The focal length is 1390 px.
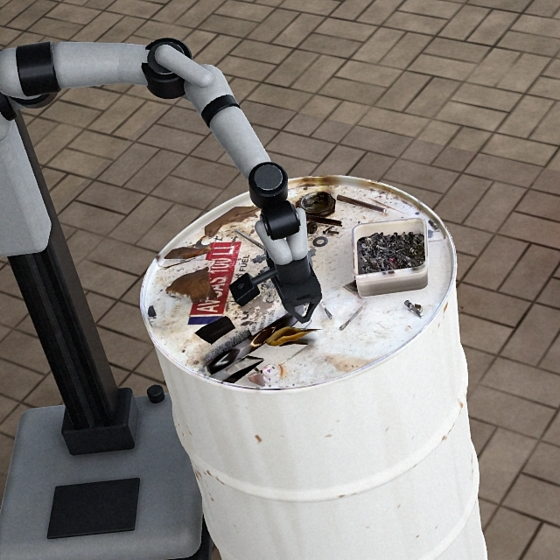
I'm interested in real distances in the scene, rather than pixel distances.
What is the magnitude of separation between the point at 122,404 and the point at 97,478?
7.04 inches

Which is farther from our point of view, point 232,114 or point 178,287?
point 178,287

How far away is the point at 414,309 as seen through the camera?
8.041ft

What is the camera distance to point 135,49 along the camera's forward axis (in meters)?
2.349

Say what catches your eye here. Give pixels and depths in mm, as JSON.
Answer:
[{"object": "large brush", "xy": [245, 339], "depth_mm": 2455}, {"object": "brown scrap", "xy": [231, 216], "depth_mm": 2746}, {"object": "yellow-brown curved scrap", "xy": [287, 335], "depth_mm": 2434}, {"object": "plastic tub", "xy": [390, 283], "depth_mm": 2482}]

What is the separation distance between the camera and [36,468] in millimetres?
3244

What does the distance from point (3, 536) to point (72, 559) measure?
0.169 m

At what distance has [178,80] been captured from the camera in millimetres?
2330

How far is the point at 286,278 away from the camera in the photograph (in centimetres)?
230.3

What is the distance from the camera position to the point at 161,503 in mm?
3098

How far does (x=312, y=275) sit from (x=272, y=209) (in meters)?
0.141

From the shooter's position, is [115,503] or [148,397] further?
[148,397]

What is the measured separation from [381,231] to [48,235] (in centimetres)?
65.6

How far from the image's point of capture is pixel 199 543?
3066 mm

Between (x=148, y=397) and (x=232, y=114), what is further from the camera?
(x=148, y=397)

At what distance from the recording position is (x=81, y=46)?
2.352 meters

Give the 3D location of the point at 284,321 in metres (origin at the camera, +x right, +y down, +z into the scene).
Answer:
(0.009, 0.074, 2.465)

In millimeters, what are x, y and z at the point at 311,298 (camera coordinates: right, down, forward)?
(53, 31, 2325)
